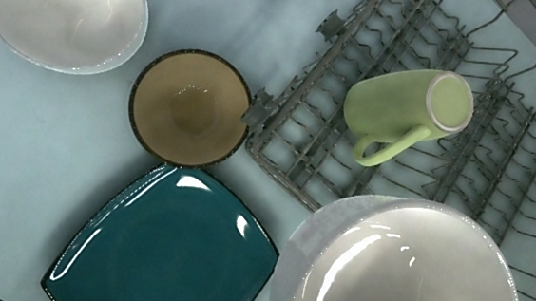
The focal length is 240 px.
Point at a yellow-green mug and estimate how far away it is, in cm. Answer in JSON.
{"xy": [443, 103], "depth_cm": 22.2}
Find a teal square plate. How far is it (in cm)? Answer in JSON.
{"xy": [182, 235], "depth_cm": 26.4}
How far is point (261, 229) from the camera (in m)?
0.268
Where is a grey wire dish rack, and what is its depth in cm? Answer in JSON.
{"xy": [259, 103], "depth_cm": 20.4}
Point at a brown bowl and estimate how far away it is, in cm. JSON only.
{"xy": [170, 117], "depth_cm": 26.5}
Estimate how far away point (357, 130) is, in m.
0.297
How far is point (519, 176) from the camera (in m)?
0.397
